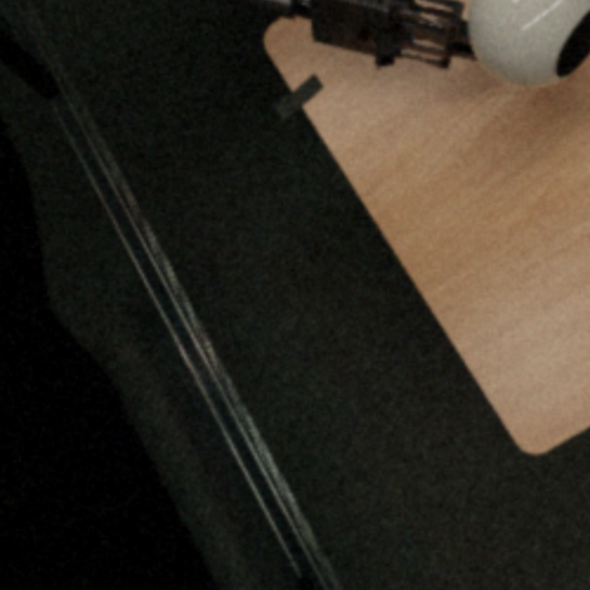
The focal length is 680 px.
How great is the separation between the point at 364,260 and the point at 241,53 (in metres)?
0.546

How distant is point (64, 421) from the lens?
1560mm

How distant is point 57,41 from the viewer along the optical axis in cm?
167.0

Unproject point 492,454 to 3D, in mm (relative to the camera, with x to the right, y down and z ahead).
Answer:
(415, 326, 1435)

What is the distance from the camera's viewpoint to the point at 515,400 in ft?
2.526

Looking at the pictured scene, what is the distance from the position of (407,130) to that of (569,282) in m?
0.253

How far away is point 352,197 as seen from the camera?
4.801ft

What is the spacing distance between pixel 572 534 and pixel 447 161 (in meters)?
0.981

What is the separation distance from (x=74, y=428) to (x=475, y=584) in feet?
2.959

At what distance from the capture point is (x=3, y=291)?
5.397 feet

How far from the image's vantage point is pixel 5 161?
1.698 metres

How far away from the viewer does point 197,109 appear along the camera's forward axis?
1.565m

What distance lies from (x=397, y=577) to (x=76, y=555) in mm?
646

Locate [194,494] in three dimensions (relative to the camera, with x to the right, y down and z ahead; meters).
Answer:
(-0.214, 0.442, 1.694)

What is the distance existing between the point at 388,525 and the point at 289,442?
0.276 m

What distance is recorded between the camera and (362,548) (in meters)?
1.566

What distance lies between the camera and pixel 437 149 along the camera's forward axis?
0.761m

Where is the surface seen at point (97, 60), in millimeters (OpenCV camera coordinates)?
(-463, -564, 1638)
